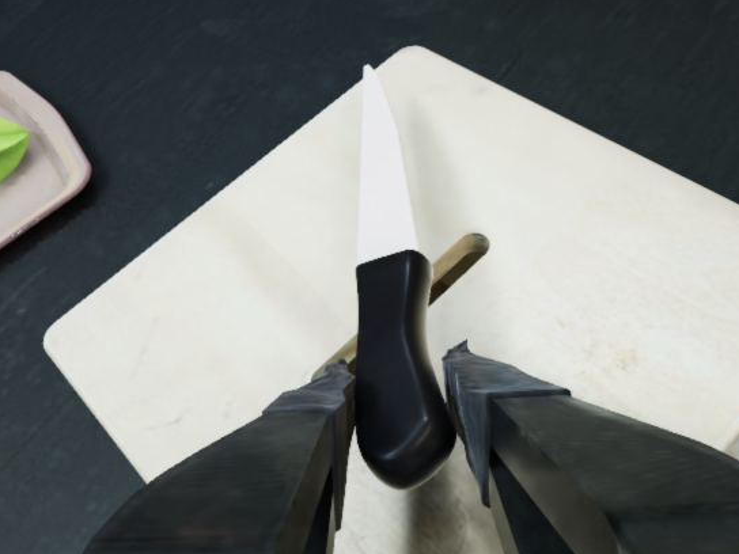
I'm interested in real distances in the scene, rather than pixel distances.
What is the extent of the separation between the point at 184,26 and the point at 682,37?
295mm

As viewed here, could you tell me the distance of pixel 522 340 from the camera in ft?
0.583

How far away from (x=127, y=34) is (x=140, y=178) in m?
0.137

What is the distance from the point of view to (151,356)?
19.5cm

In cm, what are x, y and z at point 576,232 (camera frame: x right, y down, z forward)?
(5.3, -1.1, 19.2)

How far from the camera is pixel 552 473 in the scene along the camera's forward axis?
3.67 inches

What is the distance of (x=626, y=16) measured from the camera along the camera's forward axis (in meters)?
0.399

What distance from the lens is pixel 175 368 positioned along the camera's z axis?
0.191 metres

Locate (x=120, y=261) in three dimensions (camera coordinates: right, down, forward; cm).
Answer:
(-12.5, -0.8, 36.7)

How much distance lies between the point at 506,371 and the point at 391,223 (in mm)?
51

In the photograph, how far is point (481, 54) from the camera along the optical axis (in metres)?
0.404

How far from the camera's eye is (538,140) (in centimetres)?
21.3

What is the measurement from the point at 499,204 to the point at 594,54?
22.3 centimetres

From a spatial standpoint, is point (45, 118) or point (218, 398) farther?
point (45, 118)

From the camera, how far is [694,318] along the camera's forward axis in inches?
6.80

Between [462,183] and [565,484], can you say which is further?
[462,183]

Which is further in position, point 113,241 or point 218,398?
point 113,241
